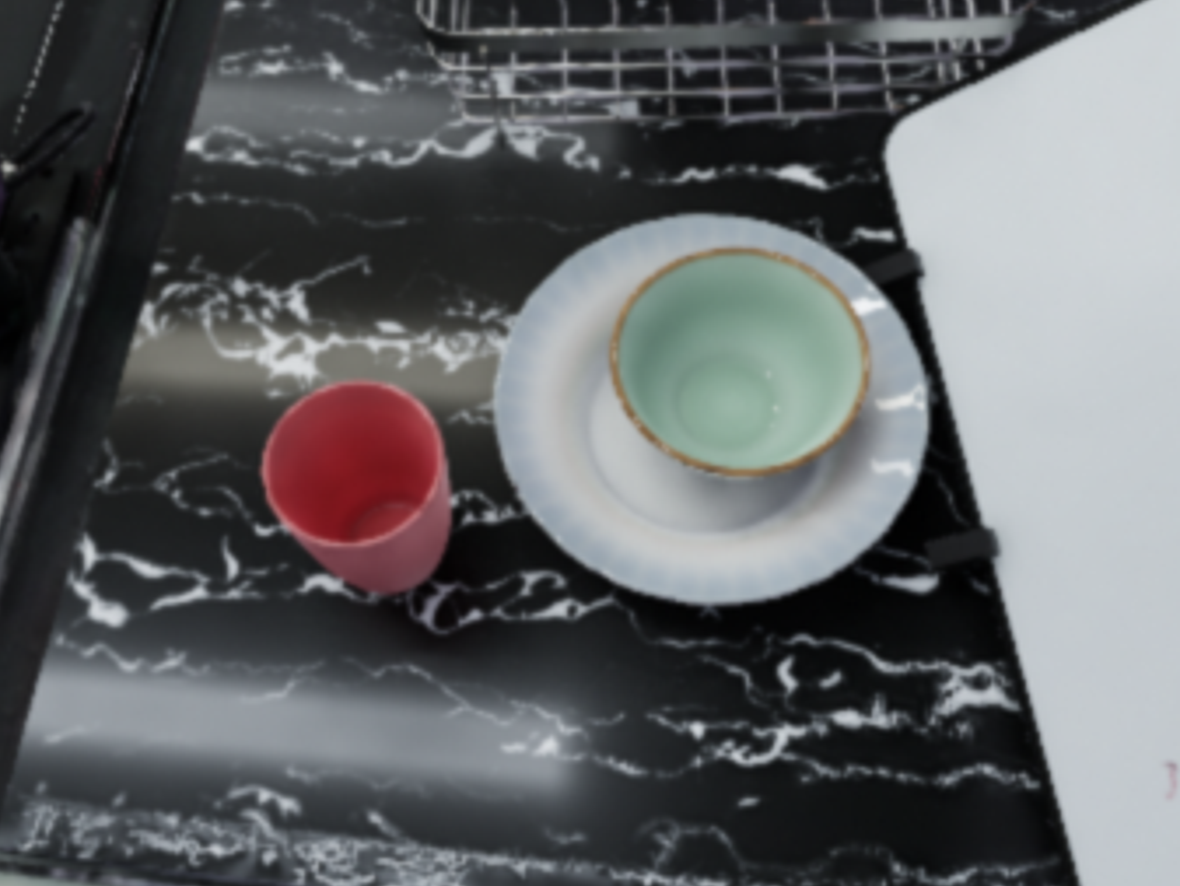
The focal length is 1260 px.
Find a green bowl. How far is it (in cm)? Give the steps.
Pixel: (793, 341)
Endpoints: (609, 364), (871, 364)
Apparent span = 871 - 609 = 262 px
Real span ≈ 12.2 cm
Depth = focal length · real span / apparent span = 1260 · 12.2 / 262 = 58.7 cm
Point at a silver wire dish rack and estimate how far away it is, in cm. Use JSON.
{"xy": [842, 33], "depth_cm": 61.5}
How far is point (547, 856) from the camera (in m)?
0.575
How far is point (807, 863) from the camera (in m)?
0.568
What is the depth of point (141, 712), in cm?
61.1
